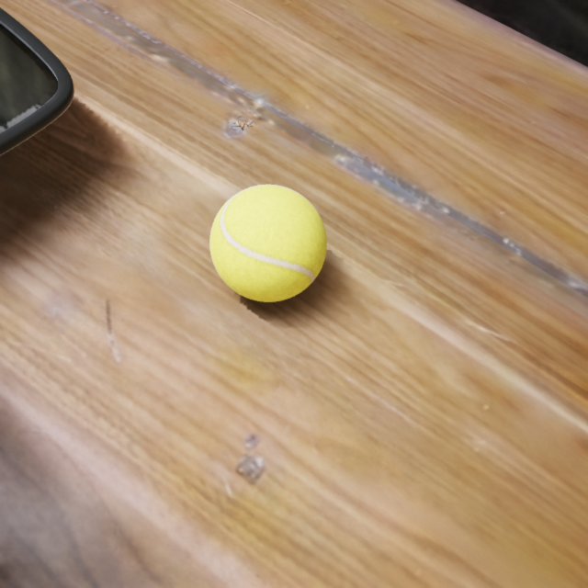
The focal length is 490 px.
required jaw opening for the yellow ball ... 6.2 cm
